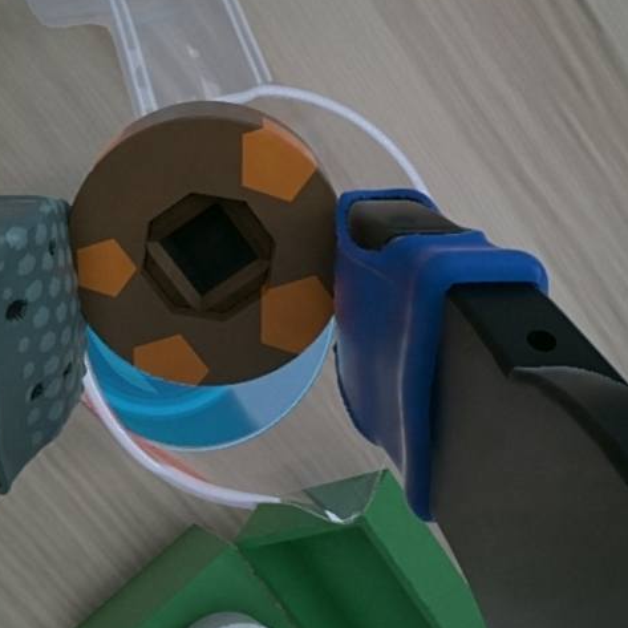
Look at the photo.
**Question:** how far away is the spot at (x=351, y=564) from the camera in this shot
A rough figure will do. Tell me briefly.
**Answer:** It's roughly 11 in from the lens.

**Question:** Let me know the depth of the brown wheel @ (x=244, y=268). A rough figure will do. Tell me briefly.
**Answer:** I'd estimate 5 in.

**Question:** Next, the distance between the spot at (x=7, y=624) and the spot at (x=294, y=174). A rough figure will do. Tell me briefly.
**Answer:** I'd say 8 in.

